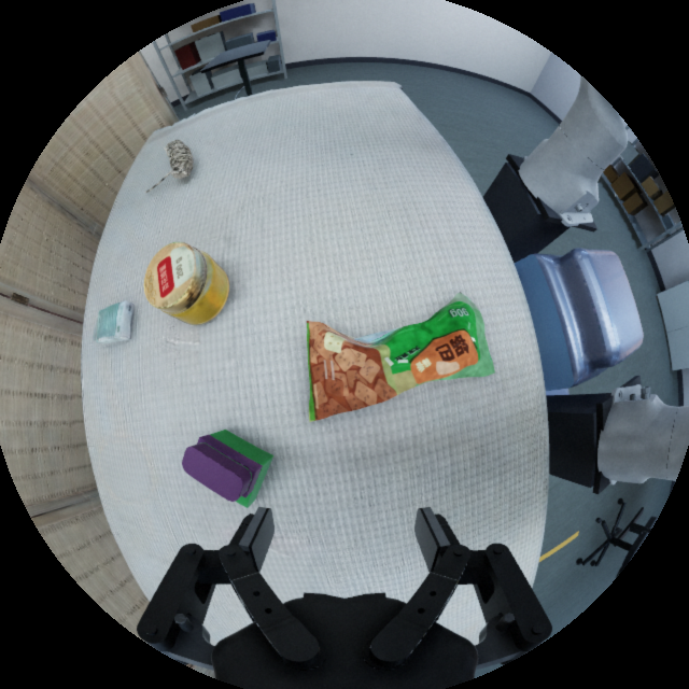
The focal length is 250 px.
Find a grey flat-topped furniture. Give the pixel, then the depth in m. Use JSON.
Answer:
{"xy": [247, 85], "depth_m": 0.726}

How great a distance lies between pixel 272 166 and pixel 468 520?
0.577m

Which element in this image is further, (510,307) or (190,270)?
(510,307)

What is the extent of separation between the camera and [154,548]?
206mm

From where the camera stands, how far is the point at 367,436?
24.6cm

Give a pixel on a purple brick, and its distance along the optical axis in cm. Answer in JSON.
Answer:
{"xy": [202, 465], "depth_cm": 16.5}

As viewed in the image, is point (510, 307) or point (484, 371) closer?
point (484, 371)

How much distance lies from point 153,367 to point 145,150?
0.618 m

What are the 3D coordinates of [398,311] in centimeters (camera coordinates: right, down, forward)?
(6.0, -3.6, 26.9)

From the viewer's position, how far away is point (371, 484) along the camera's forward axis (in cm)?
23.5

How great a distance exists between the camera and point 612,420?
0.216m

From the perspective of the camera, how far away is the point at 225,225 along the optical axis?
0.960 ft

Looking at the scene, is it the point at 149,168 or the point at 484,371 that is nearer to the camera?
the point at 484,371

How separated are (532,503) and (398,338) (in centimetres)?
30.4

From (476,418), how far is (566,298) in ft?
1.052

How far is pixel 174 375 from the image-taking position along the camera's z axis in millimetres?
256

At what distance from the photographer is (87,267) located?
432mm

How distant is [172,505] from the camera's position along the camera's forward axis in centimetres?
22.4

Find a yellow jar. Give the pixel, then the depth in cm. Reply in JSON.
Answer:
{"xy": [209, 307], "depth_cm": 24.0}

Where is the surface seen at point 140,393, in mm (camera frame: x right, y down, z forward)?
(-277, 67, 251)
